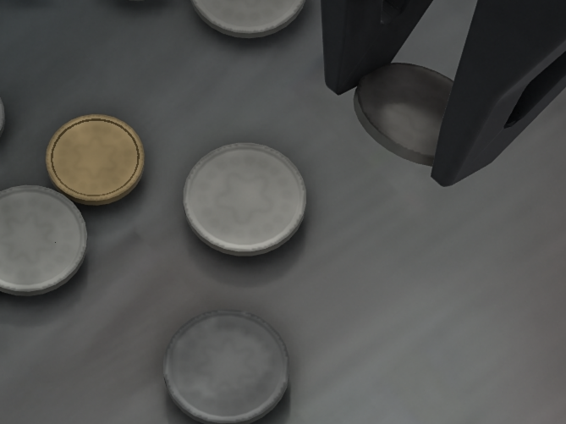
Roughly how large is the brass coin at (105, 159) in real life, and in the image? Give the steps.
Actual size ≈ 2.0 cm
Edge pixels: (45, 159), (144, 159)
Apparent size = 144 - 45 = 99 px
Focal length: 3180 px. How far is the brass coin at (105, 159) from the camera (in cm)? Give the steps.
Distance from the camera = focal length · actual size / apparent size = 3180 · 2.0 / 99 = 64.2 cm
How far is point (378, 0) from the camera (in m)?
0.536
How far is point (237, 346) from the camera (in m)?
0.630
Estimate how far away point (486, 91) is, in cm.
51.1
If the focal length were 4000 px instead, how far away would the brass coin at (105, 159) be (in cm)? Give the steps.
Distance from the camera = focal length · actual size / apparent size = 4000 · 2.0 / 99 = 80.8 cm
